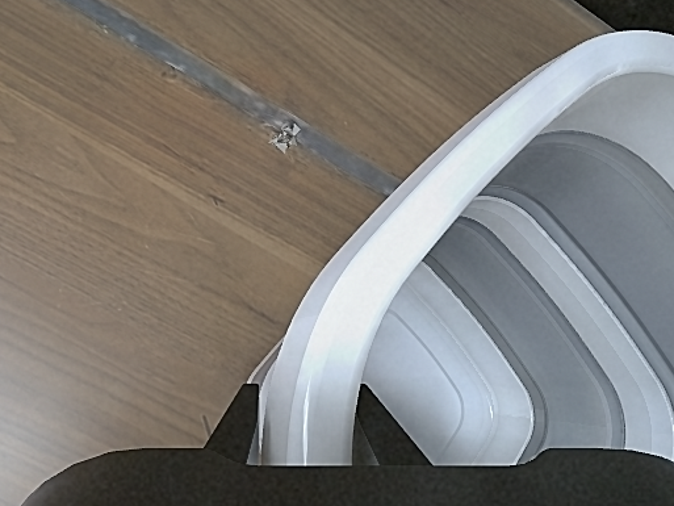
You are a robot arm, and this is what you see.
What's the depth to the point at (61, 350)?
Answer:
Its depth is about 0.291 m.
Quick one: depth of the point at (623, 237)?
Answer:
Approximately 0.273 m.
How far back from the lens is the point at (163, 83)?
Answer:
0.347 m or so.
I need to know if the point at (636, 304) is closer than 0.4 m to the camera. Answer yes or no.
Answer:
Yes.
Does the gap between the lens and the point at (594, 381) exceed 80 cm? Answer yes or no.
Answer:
No.
